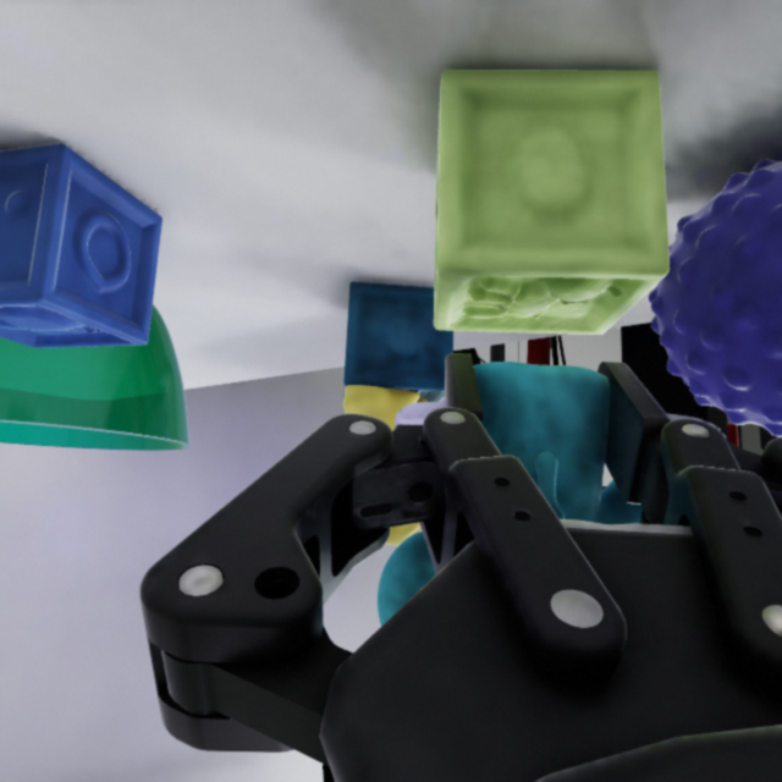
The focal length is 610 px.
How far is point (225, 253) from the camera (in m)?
0.281
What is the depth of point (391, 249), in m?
0.269
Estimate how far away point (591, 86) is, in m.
0.151
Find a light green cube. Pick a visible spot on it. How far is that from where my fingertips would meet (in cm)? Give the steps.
Where the fingertips would meet: at (530, 387), depth ~ 17.0 cm
Light green cube: at (546, 236), depth ~ 14.7 cm
Ahead = object depth - fingertip depth = 14.7 - 17.0 = -2.3 cm
Right of the fingertips ~ -0.1 cm
Down from the fingertips ~ -3.6 cm
Total distance = sqrt(ahead**2 + right**2 + down**2) = sqrt((-2.3)**2 + (-0.1)**2 + (-3.6)**2) = 4.3 cm
